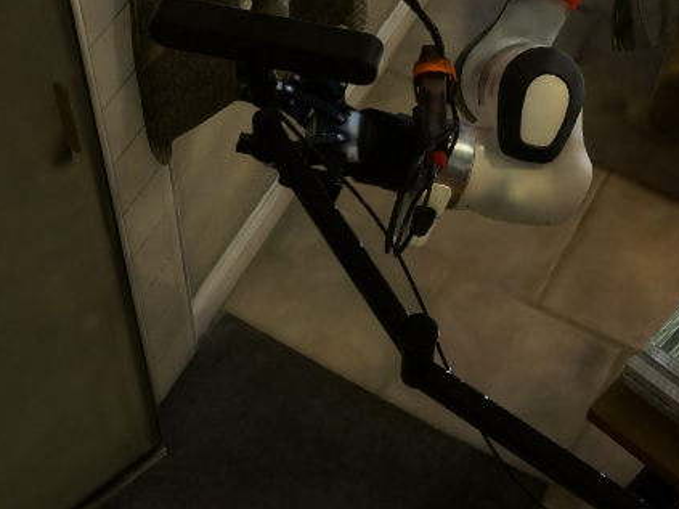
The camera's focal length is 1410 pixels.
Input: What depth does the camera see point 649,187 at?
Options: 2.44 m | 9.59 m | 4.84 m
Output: 2.44 m
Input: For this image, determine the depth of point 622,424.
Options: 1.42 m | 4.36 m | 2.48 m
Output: 1.42 m
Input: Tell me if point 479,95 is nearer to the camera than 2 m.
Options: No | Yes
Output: Yes
